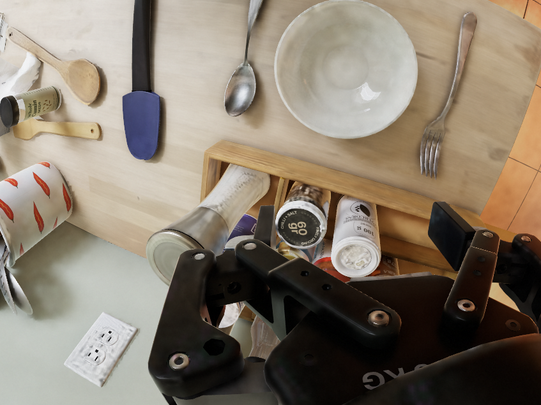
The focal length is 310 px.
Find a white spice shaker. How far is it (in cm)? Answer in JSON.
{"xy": [361, 240], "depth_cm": 28.8}
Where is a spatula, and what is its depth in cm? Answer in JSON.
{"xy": [140, 114], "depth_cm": 38.1}
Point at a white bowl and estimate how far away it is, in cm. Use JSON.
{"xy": [326, 73], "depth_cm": 33.2}
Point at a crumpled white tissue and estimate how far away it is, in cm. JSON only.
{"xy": [11, 78], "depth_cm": 36.3}
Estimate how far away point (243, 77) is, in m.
0.352
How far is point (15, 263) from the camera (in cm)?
38.9
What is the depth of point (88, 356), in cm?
31.5
